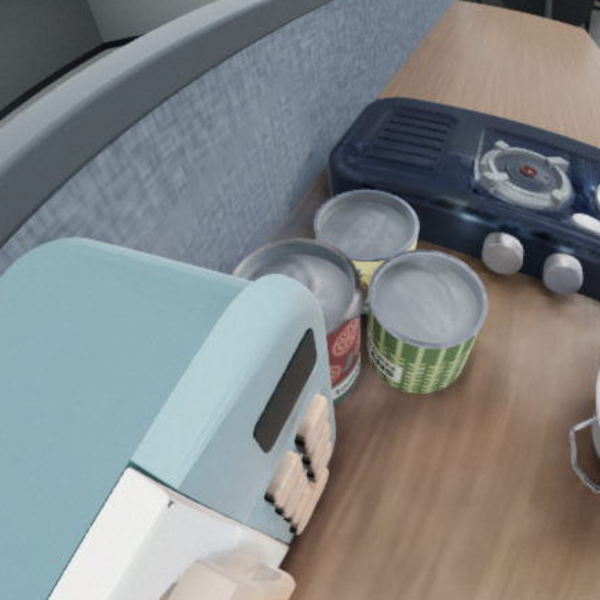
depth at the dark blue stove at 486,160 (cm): 27.8
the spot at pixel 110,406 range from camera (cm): 7.0
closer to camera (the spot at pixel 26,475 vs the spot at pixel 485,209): spot at pixel 26,475
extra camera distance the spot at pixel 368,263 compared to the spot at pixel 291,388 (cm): 12.3
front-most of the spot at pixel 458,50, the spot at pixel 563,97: spot at pixel 563,97
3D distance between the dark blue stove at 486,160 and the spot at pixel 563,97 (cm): 34.3
